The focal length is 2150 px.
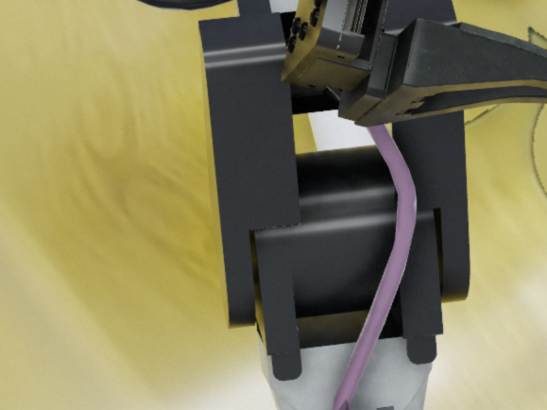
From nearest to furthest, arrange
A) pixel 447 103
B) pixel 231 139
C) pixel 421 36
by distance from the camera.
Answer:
pixel 421 36 → pixel 447 103 → pixel 231 139

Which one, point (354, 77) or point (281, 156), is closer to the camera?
point (354, 77)

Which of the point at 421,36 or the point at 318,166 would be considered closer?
the point at 421,36

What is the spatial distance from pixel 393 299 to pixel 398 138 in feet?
0.225

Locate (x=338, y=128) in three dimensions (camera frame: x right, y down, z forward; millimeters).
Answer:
(34, -40, 1136)

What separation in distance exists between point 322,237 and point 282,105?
0.056 m

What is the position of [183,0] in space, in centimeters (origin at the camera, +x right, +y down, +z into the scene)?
(-3.0, -6.7, 70.9)

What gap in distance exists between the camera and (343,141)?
113.4 cm

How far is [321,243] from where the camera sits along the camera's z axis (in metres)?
0.780

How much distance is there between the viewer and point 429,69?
624mm

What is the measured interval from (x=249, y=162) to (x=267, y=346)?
0.238ft

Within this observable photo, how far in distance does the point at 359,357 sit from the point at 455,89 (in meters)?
0.174

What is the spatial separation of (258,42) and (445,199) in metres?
0.091

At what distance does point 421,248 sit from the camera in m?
0.784

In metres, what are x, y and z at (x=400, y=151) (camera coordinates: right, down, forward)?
(0.045, -0.019, 0.766)

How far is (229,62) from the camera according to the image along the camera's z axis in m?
0.747

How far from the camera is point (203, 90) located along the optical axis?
77.8 cm

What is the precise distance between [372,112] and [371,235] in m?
0.123

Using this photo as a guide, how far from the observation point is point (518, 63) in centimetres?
63.9

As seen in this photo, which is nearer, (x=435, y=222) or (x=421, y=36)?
(x=421, y=36)

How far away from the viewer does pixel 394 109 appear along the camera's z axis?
2.154ft

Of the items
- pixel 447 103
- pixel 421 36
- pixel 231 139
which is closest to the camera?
pixel 421 36

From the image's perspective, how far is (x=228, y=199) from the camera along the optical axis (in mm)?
766
